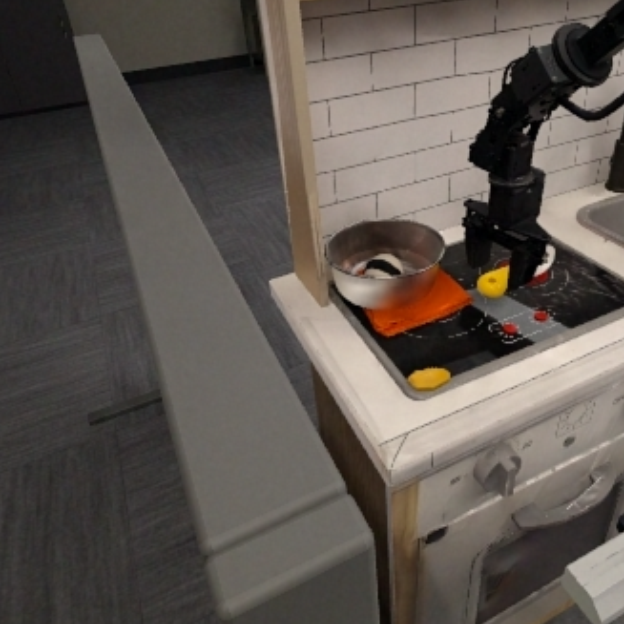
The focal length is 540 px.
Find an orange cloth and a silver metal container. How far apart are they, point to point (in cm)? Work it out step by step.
Orange cloth: pixel (397, 321), depth: about 51.1 cm
Silver metal container: pixel (355, 241), depth: about 58.8 cm
Gap in the image plane: about 8.7 cm
Depth gap = 58.8 - 51.1 = 7.7 cm
Distance = sqrt(gap in the image plane^2 + depth gap^2) = sqrt(8.7^2 + 7.7^2) = 11.6 cm
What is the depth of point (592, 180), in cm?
76.1
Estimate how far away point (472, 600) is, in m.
0.564
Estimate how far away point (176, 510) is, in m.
1.086
